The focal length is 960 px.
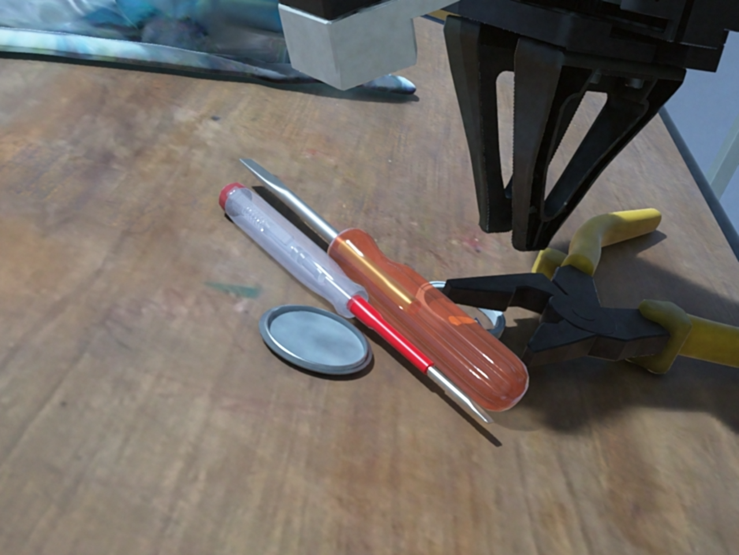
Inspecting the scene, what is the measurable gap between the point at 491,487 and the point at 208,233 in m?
0.14

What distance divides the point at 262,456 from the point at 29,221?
0.413ft

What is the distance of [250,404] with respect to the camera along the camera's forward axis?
10.66 inches

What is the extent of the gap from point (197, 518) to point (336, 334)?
0.338 ft

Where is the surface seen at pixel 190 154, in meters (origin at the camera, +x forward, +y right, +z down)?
(0.410, -0.077, -0.053)

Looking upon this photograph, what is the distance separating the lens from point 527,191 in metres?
0.32

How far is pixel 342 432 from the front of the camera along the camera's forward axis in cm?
27.3

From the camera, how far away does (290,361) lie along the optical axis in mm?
292

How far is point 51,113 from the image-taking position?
40.0cm

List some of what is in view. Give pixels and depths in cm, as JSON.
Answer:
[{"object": "orange handled screwdriver", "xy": [394, 297], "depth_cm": 32.7}, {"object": "yellow handled pliers", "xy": [592, 335], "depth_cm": 33.2}, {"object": "grey round disc", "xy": [318, 351], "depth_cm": 30.4}]

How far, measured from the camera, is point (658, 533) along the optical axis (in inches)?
11.03

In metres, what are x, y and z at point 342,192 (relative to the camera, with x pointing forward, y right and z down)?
(0.428, -0.012, -0.038)

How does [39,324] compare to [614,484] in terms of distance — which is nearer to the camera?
[39,324]

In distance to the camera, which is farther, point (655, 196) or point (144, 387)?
point (655, 196)

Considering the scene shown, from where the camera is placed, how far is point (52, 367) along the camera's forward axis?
257mm

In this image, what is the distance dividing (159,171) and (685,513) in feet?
0.77

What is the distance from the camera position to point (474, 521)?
0.26 meters

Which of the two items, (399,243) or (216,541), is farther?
(399,243)
